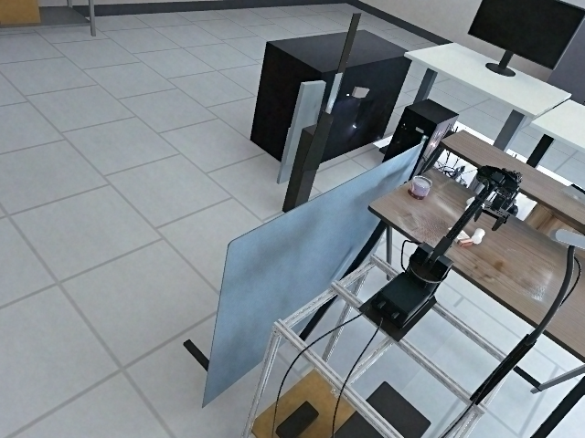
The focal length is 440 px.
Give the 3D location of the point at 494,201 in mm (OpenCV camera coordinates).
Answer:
(625, -55, 1374)

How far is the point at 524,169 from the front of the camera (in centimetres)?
157.7

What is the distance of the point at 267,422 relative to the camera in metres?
1.397

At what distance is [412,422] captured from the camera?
3.833 feet

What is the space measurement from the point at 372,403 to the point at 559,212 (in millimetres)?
844

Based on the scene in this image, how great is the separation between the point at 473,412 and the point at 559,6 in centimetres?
256.4

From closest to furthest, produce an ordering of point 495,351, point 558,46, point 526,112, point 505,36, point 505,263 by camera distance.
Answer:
point 495,351 → point 505,263 → point 526,112 → point 558,46 → point 505,36

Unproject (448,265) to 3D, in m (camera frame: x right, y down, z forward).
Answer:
(0.378, 0.114, 1.079)

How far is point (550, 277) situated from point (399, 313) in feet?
2.014

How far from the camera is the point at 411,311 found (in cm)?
105.6

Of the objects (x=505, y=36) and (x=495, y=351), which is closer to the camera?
(x=495, y=351)

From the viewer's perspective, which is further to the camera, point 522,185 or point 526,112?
point 526,112

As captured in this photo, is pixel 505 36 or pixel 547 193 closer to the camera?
pixel 547 193

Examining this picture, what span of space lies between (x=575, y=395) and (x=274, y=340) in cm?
104.2

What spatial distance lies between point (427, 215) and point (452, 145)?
311 mm

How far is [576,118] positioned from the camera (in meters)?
2.535

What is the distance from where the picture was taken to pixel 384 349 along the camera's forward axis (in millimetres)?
1058

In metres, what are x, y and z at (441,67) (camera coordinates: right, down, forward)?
(0.911, -0.927, 2.728)

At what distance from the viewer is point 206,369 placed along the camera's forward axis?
5.464ft

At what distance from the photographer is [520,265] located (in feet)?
4.503

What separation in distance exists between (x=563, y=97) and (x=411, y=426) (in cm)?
251.1

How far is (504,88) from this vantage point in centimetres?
267.0

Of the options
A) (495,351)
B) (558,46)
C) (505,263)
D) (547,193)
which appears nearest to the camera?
(495,351)
